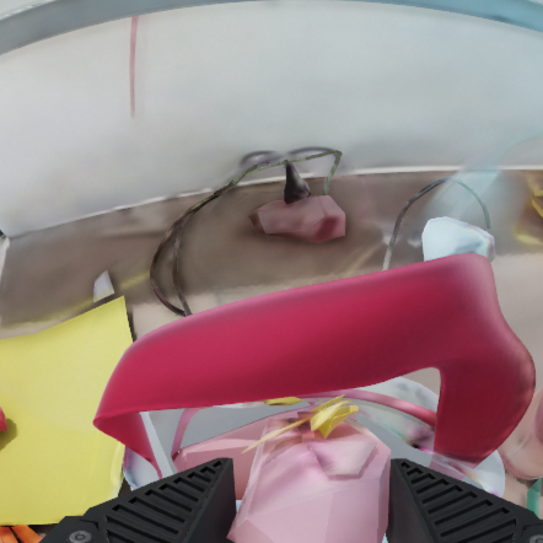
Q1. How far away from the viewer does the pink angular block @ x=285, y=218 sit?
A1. I'd estimate 45.6 centimeters.

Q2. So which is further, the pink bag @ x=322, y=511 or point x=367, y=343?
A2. Point x=367, y=343 is the more distant one.

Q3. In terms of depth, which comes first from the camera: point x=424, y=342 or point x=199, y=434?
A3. Should be point x=424, y=342.

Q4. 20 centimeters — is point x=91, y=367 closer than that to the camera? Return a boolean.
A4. False

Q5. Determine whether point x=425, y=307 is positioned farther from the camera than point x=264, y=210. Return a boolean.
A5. False

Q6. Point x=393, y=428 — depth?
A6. Point x=393, y=428 sits about 21.1 centimeters away.

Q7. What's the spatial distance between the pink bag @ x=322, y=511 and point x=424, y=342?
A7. The distance is about 8.5 centimeters.

